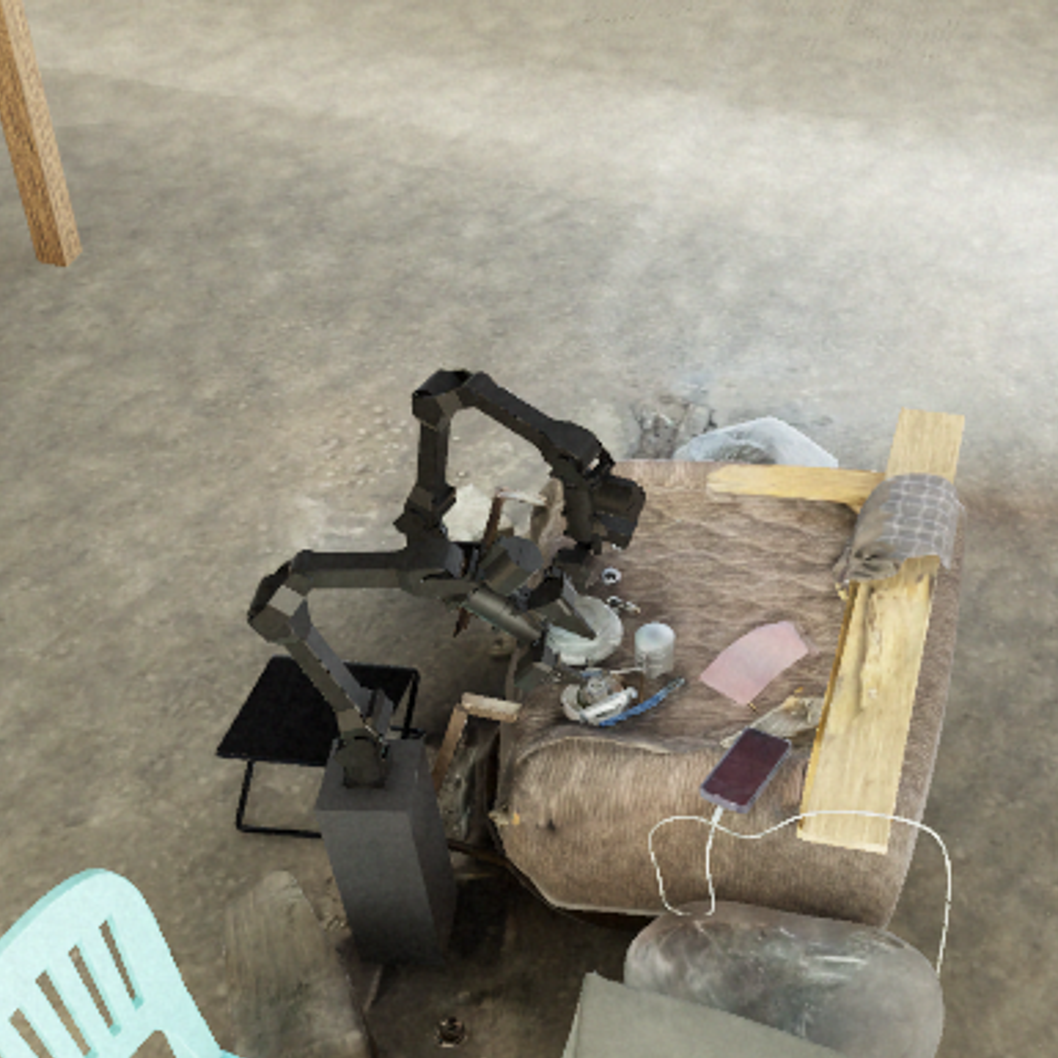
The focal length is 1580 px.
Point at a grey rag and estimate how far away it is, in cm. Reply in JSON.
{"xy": [888, 518], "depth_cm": 264.5}
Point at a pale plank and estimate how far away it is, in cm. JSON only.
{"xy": [850, 765], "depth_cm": 228.4}
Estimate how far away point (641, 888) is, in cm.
237.9
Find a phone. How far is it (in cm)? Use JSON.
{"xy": [729, 779], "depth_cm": 229.5}
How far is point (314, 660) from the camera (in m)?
2.20
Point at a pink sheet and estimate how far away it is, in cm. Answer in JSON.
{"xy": [770, 655], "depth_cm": 255.9}
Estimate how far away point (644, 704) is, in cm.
247.4
